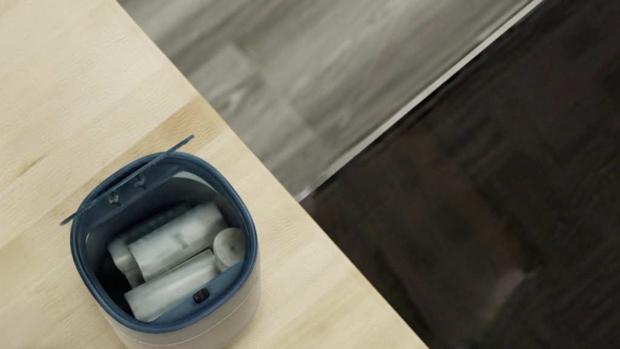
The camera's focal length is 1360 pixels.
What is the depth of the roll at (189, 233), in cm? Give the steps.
Physical size ≈ 8.1 cm
Opposite edges: (135, 264), (222, 215)
Size in pixels = √((222 - 135)² + (264 - 215)²) = 100 px
Distance = focal length · physical size / size in pixels = 1360 · 8.1 / 100 = 110.2 cm
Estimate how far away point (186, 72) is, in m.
2.155
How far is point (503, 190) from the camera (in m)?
2.093
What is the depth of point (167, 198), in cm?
115.1
